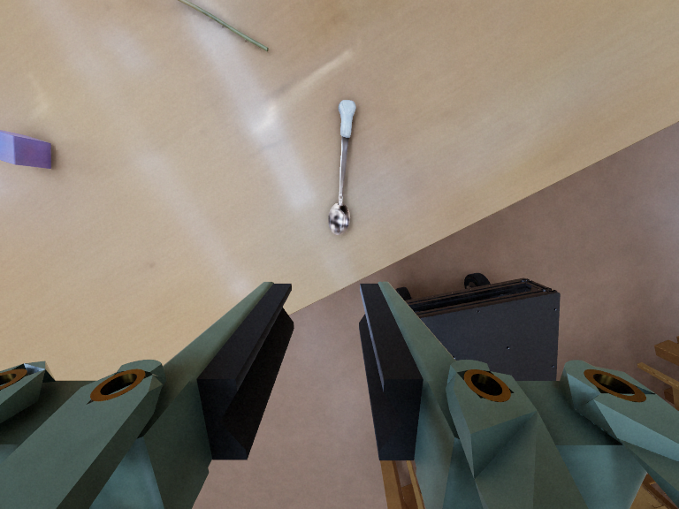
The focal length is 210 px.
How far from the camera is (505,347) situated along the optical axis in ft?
2.421

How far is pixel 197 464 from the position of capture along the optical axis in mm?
41

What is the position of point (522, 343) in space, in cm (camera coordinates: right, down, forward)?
(63.4, 30.7, 73.4)

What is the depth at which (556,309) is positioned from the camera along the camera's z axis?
70.3 cm

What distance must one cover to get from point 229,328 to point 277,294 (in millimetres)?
23

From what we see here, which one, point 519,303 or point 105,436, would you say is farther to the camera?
point 519,303

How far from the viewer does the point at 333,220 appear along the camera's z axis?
26.4 cm

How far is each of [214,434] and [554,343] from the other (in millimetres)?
1069

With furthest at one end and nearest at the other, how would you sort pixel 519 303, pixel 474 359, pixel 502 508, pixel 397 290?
pixel 397 290, pixel 474 359, pixel 519 303, pixel 502 508

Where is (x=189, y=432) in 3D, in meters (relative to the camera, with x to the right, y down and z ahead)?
(-0.028, 0.033, 0.039)

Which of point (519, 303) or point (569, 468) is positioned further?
point (519, 303)

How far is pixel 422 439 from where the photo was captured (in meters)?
0.041

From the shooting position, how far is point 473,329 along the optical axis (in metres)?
0.720

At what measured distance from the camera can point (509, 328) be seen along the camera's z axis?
0.719m

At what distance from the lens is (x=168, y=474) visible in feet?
0.112

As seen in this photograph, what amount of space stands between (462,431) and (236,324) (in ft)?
0.176

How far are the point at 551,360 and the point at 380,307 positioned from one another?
3.501ft
